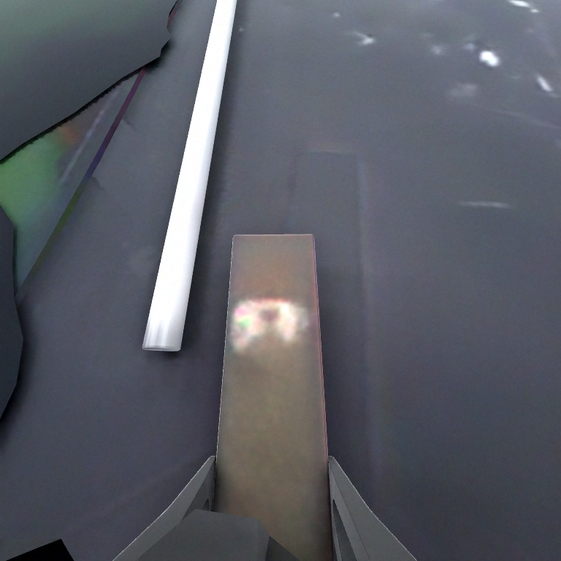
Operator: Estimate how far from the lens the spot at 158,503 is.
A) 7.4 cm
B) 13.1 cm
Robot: B
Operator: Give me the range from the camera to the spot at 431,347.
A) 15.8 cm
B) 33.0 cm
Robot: A
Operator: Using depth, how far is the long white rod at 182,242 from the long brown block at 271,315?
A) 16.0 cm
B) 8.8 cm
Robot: B
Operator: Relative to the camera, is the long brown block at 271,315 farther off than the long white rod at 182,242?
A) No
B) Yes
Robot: A
